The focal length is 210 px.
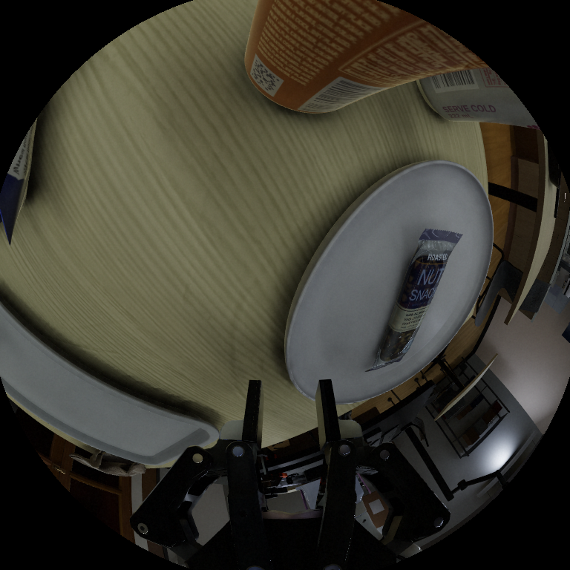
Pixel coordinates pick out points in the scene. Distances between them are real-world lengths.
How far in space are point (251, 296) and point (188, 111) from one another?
108 mm

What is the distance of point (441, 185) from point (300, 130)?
112mm

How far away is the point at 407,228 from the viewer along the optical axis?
12.3cm

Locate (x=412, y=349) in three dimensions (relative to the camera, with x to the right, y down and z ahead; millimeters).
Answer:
(157, 79, 213)

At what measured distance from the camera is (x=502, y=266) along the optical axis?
0.886 metres

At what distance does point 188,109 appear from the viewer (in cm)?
6.4

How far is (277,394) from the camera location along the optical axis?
18.5 cm

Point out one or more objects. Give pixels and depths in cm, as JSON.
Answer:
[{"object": "nut bar", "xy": [407, 317], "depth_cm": 14.5}, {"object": "chair", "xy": [508, 272], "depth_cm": 89.0}, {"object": "grey tray", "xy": [105, 407], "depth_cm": 14.0}]

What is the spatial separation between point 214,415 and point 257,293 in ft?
0.532

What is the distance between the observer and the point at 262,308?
0.129 metres

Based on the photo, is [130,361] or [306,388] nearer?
[130,361]

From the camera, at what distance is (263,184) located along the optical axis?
93mm

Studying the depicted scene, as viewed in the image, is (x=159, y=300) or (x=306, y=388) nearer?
(x=159, y=300)

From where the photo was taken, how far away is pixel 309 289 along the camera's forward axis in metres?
0.119

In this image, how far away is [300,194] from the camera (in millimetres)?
100

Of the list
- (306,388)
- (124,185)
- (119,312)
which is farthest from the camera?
(306,388)

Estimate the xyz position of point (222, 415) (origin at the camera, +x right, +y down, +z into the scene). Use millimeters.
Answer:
(-68, 141, 186)

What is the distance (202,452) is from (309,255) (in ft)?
0.383
